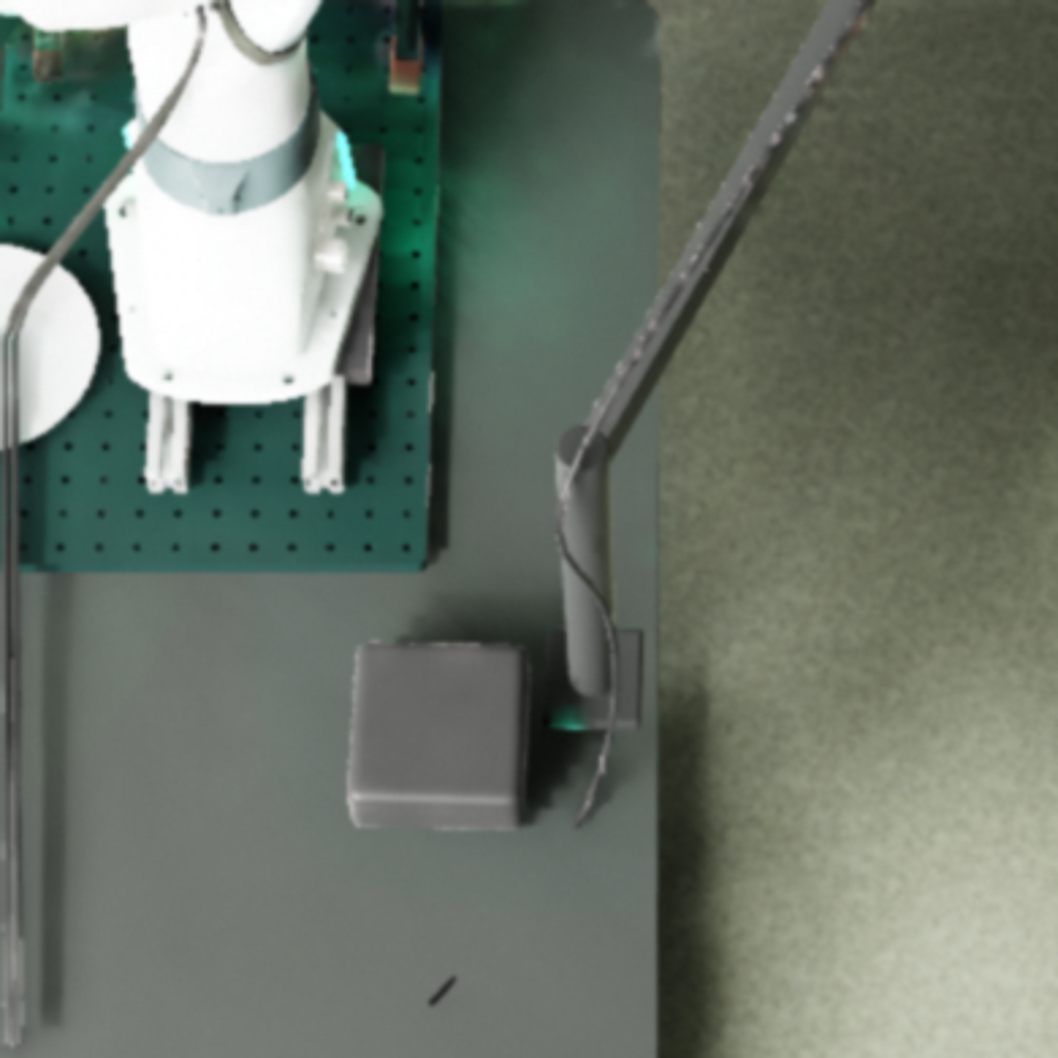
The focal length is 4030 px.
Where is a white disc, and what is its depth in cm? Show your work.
Pixel: (66, 362)
Opposite edges: (19, 355), (96, 355)
Span in the image = 96 − 19 = 77 px
Physical span ≈ 5.4 cm
Depth = focal length × physical span / span in the image = 4030 × 5.4 / 77 = 282.6 cm
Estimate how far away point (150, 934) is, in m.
2.58
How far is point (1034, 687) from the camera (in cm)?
371.7
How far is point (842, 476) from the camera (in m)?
3.81
